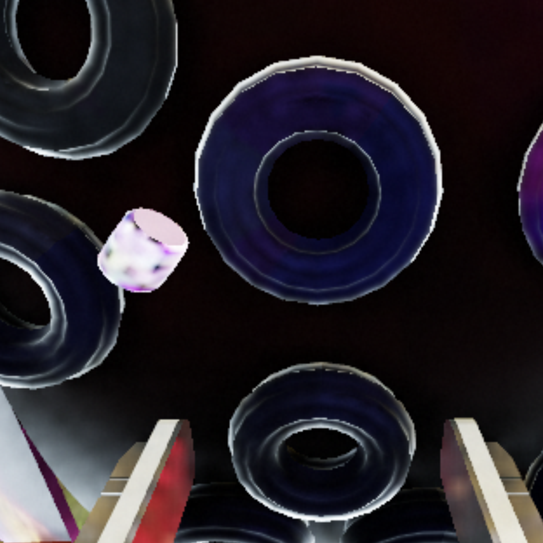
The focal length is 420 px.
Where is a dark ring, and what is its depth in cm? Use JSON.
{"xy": [329, 385], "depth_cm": 10.7}
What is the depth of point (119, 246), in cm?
7.2
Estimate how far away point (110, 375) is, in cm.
12.3
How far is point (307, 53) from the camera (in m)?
0.09
